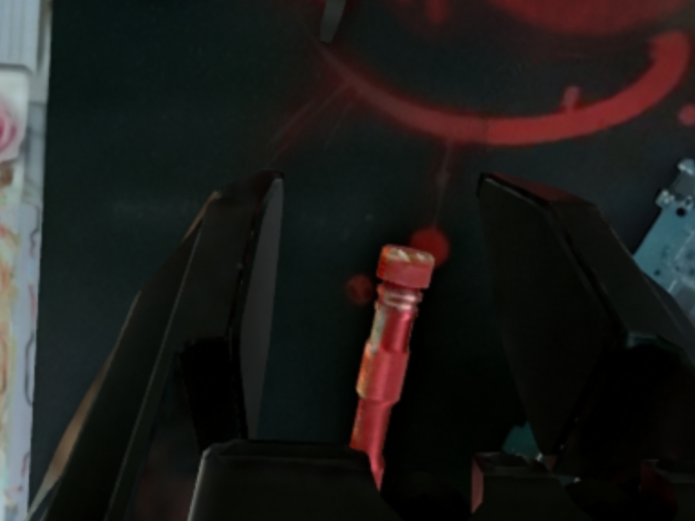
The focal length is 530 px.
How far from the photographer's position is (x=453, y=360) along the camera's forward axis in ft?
0.558

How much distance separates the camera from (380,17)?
15.4 cm

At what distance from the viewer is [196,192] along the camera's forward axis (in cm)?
16.3

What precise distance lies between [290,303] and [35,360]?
0.086m

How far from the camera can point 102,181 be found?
0.533 ft

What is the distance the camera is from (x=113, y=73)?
0.516 feet

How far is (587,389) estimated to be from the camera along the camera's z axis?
0.067m

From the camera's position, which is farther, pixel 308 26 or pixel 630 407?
pixel 308 26

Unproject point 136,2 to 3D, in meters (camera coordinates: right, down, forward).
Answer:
(-0.066, -0.080, 0.154)

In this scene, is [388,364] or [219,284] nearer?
[219,284]

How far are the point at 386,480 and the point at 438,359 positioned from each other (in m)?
0.042

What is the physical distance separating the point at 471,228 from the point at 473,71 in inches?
1.88

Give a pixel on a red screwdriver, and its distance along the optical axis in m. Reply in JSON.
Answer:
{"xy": [377, 395], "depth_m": 0.160}

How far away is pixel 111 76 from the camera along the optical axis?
0.157 m

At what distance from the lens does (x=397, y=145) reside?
0.525 feet

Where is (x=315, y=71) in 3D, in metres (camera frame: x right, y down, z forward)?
(-0.010, -0.058, 0.157)

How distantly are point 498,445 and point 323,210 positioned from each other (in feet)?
0.299

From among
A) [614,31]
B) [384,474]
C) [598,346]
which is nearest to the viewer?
[598,346]
